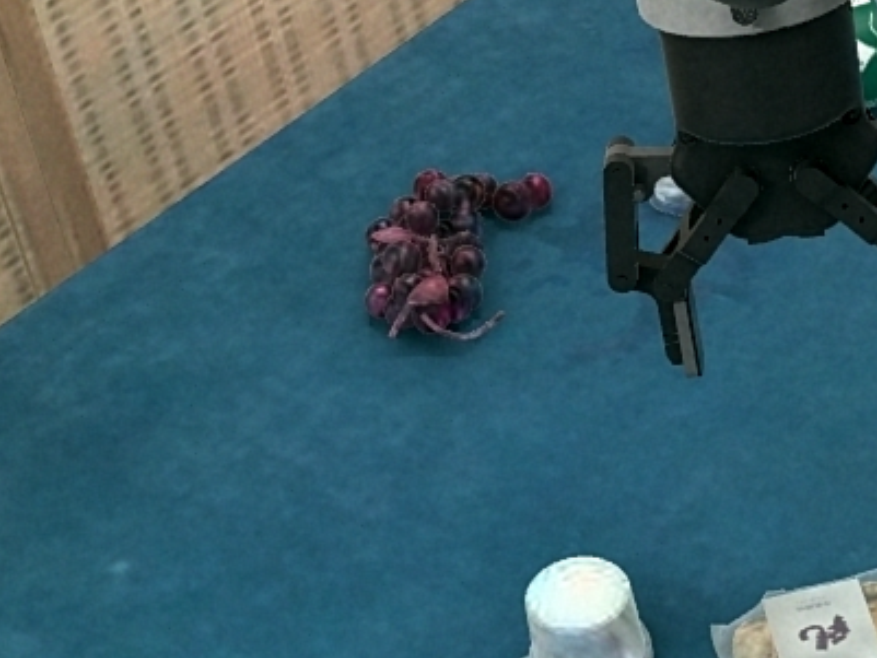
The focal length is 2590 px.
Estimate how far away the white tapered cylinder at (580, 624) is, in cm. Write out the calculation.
Actual span ≈ 4.8 cm
Endpoints: (531, 637), (636, 611)
Apparent span = √((636 - 531)² + (637 - 611)²) = 108 px
Depth = focal length · actual span / apparent span = 2590 · 4.8 / 108 = 115.1 cm
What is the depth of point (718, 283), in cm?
136.9
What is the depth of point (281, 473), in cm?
132.0
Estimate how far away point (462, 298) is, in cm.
137.3
